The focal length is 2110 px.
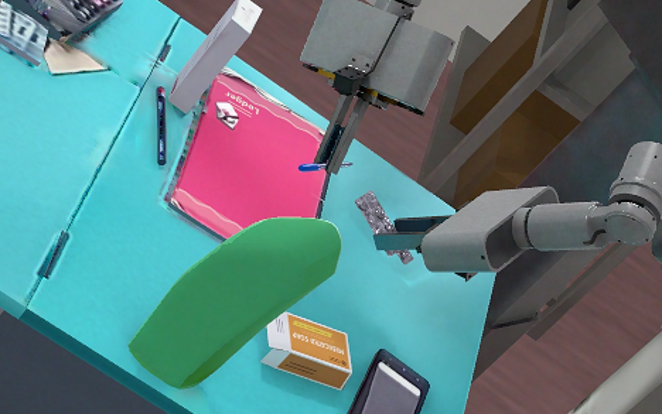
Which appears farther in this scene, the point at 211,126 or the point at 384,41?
the point at 211,126

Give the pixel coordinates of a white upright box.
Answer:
(197,67)

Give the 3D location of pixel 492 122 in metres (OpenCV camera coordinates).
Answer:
(0.332, -0.174, 4.322)

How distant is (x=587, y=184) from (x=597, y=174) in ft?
0.071

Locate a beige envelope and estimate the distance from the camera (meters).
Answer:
(55, 57), 2.484 meters

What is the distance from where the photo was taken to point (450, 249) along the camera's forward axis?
91.74 inches

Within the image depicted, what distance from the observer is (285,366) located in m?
2.365

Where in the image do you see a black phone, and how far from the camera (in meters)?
(388, 386), 2.447 meters

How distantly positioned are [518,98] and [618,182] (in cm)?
200.5

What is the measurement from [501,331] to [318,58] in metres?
0.775

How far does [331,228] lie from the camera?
2.204 meters

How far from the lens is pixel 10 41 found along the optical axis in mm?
2443

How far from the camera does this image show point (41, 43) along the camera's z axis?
2.473 meters

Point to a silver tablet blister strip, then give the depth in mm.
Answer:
(371,207), 2484 mm

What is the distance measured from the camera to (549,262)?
2943mm

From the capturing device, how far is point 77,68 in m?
2.494

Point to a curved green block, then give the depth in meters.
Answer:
[287,262], 2.185 meters

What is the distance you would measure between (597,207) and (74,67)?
2.117ft

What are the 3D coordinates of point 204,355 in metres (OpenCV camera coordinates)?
(-0.134, 0.157, 2.232)

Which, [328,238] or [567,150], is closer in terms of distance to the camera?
[328,238]

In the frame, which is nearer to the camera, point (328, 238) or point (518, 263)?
point (328, 238)

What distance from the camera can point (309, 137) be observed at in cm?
267.1
